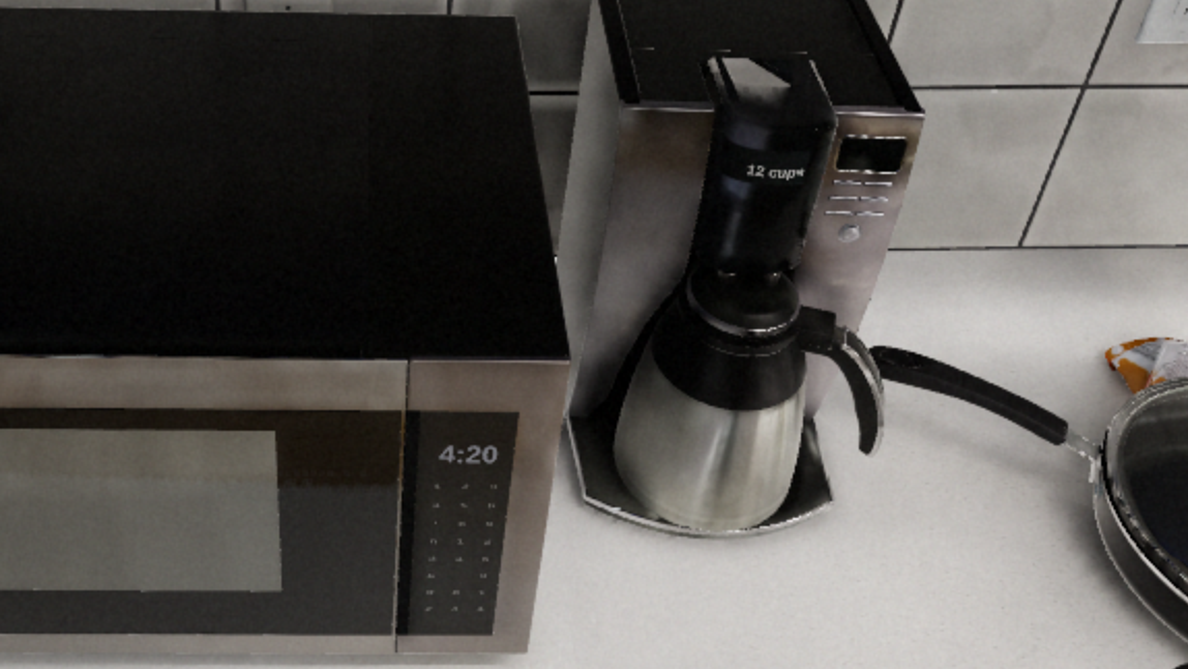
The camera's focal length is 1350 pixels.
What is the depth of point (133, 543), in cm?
89.3
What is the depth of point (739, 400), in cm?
101.1
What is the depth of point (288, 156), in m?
0.943
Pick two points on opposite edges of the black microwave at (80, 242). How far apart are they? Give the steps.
Physical size ~ 48.1 cm
Edge pixels: (79, 652), (82, 8)
Size in pixels = sqrt((82 - 79)**2 + (652 - 8)**2) = 644 px
